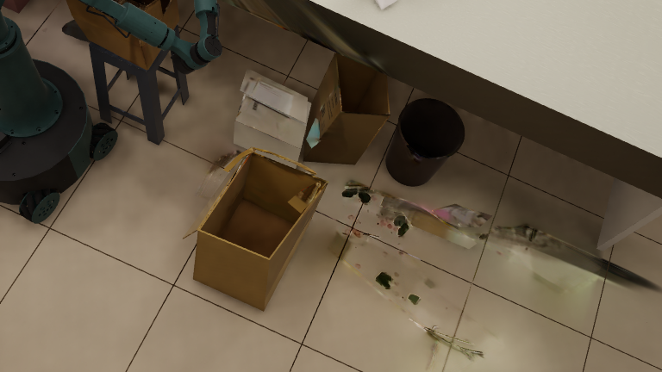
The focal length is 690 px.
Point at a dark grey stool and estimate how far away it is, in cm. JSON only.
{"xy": [150, 120], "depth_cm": 258.6}
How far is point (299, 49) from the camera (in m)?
3.03
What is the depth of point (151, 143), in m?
2.74
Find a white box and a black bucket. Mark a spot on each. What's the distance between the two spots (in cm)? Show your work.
White box: pixel (277, 118), depth ≈ 265.1 cm
Black bucket: pixel (433, 145), depth ≈ 286.8 cm
Gap in the image plane ≈ 63.5 cm
Depth gap = 286.8 - 265.1 = 21.7 cm
Distance = sqrt(gap in the image plane^2 + depth gap^2) = sqrt(63.5^2 + 21.7^2) = 67.1 cm
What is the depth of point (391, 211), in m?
2.79
